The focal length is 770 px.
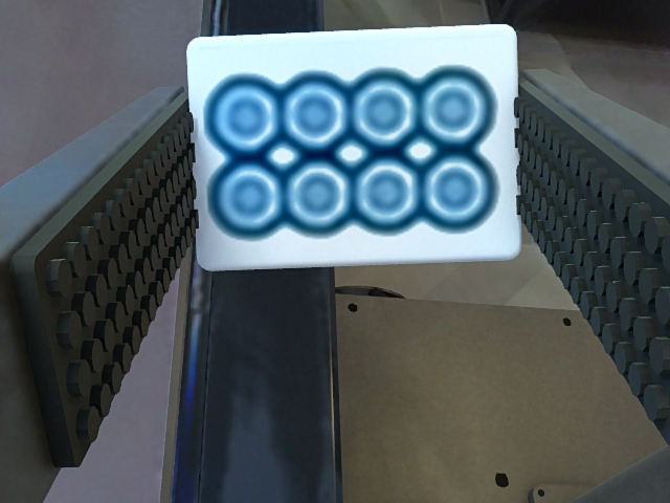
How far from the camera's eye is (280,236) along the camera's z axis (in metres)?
0.120

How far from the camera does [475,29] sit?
118 mm

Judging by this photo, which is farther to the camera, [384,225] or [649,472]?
[649,472]

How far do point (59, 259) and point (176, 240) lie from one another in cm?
4.2

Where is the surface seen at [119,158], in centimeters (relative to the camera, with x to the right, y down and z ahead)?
(-2.5, -1.1, 8.7)

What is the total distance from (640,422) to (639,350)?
75.0cm

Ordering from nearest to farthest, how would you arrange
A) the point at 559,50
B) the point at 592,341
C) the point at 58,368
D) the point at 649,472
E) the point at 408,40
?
the point at 58,368 < the point at 408,40 < the point at 649,472 < the point at 592,341 < the point at 559,50

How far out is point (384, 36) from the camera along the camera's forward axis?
11.8 centimetres

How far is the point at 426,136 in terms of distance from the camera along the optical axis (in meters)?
0.119

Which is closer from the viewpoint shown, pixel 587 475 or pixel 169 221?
pixel 169 221

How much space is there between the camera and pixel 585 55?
1.456m

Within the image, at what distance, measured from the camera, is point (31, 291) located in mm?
60

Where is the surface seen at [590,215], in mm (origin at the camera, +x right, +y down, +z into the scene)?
(27, -4, 82)

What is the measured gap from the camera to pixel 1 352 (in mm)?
58

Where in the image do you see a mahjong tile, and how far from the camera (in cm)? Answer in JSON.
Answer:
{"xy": [315, 169], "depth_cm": 11.9}

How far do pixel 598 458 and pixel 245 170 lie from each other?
69.0 cm

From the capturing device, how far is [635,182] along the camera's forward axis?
0.072 meters
